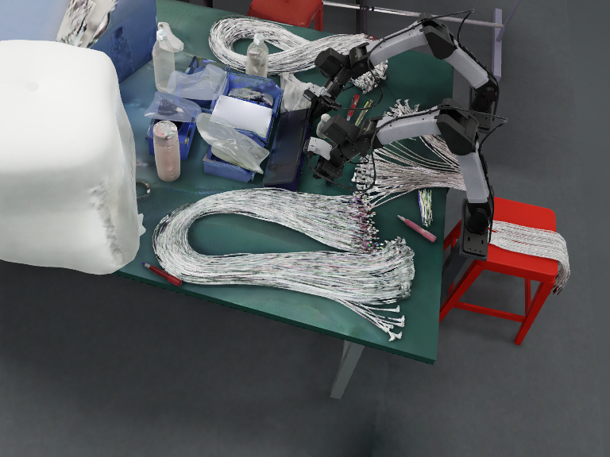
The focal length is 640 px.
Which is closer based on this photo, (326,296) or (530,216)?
(326,296)

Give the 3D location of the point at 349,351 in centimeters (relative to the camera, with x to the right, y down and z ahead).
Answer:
(14.2, 39.0, 203.6)

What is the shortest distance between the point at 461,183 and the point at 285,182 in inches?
22.71

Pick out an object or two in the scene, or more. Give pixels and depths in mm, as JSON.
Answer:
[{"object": "stool", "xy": [496, 262], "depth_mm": 2242}, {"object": "flat dark case", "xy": [287, 167], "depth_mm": 1924}]

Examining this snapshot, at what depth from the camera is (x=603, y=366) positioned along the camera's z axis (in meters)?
2.570

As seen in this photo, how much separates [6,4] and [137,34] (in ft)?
1.259

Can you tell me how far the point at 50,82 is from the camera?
1501 millimetres

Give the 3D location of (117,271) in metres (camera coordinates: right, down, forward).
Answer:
(-0.507, 0.117, 1.738)

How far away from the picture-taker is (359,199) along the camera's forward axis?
192.6 cm

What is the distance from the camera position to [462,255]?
73.81 inches

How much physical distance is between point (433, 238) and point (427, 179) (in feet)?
0.724

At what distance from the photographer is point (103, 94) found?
5.055ft

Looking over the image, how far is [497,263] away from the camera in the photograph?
2242 mm

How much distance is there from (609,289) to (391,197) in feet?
4.528

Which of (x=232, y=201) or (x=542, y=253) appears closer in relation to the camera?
(x=232, y=201)

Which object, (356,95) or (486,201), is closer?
(486,201)

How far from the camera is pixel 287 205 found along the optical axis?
6.142ft

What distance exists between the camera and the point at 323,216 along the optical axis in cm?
186.5
